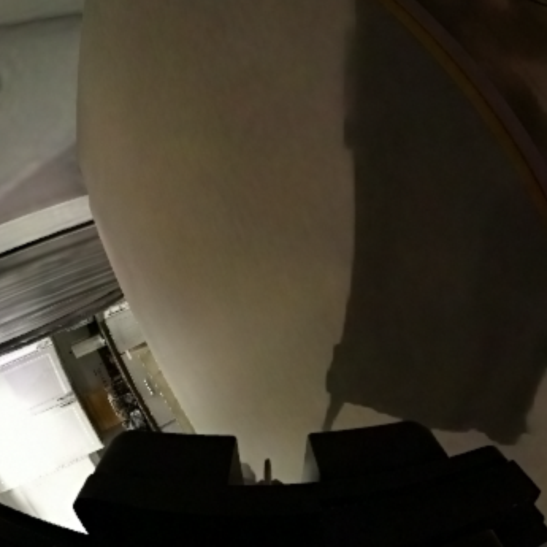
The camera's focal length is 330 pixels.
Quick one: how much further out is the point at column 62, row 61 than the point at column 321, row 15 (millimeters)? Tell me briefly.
That's about 537 millimeters.

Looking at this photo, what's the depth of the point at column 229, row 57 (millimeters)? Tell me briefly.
Somewhere near 133 millimeters.

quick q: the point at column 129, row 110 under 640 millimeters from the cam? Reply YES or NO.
YES

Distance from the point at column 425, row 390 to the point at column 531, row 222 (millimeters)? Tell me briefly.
Estimated: 80 millimeters.

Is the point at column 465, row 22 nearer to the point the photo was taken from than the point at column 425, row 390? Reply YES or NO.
NO

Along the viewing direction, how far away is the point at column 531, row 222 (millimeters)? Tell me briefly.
Maybe 69 millimeters.

